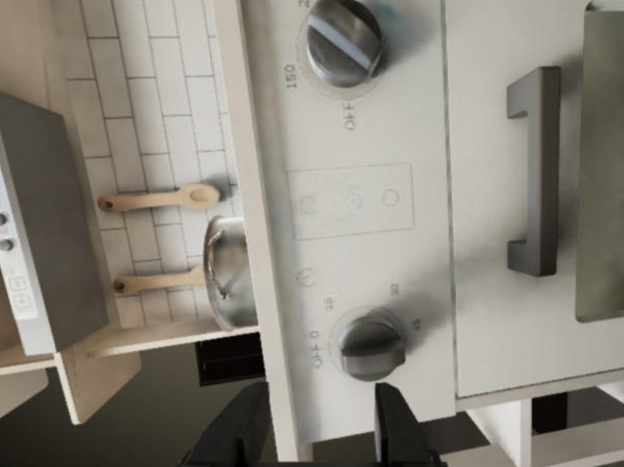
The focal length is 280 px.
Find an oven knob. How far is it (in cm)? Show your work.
Position in the image: (350, 61)
Edges: (307, 38), (383, 47)
Size in pixels = √((383 − 307)² + (47 − 38)²) = 77 px
Real size ≈ 4.0 cm
Depth = focal length × real size / size in pixels = 280 × 4.0 / 77 = 14.5 cm
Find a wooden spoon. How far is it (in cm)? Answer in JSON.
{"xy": [194, 198], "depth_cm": 38.6}
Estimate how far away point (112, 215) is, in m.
0.394
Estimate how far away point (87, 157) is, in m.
0.380
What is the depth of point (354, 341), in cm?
17.2
